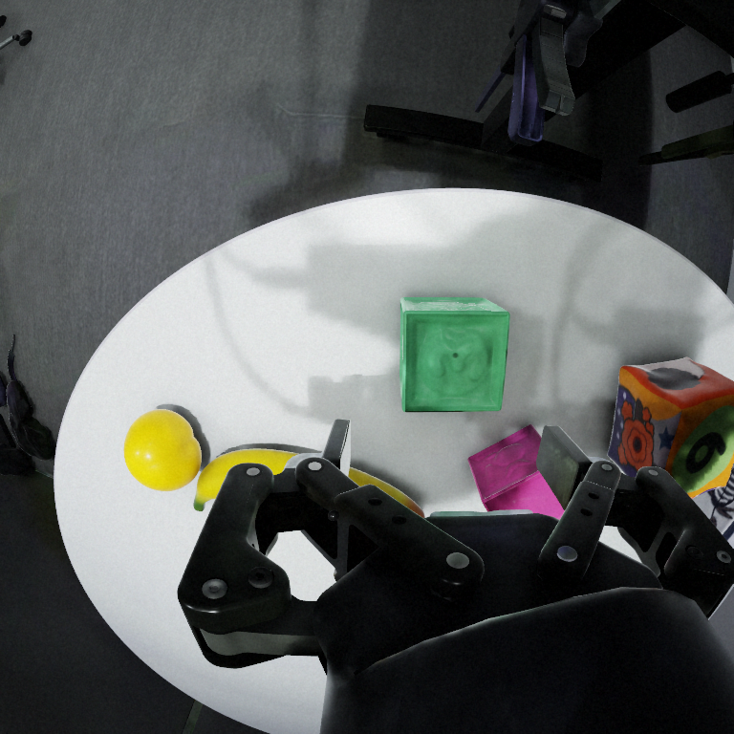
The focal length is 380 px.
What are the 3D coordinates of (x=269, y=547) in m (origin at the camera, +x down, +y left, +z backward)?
(0.057, 0.030, -0.107)

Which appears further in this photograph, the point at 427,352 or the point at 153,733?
the point at 153,733

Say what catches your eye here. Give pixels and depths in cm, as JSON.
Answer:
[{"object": "green block", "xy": [442, 351], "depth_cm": 18.6}, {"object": "yellow fruit", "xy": [160, 441], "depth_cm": 22.5}]

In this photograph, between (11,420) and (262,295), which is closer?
(262,295)

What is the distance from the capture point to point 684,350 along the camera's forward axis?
227 mm

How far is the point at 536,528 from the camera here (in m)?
0.087

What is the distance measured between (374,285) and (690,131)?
4.373ft

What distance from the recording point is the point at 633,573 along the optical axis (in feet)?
0.213

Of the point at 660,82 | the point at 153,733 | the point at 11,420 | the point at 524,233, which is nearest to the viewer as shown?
the point at 524,233

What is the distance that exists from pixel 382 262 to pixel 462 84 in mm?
892

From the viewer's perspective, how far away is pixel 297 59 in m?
0.767

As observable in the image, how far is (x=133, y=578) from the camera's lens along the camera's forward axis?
1.134ft

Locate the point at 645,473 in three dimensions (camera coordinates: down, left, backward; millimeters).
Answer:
(37, -97, -103)

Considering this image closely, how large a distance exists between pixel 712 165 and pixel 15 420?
2788 millimetres

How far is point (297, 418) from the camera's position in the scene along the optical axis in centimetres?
26.1

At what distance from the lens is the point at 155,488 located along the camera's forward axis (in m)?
0.230

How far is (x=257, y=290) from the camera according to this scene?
236 mm

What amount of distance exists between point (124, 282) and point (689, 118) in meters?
1.870
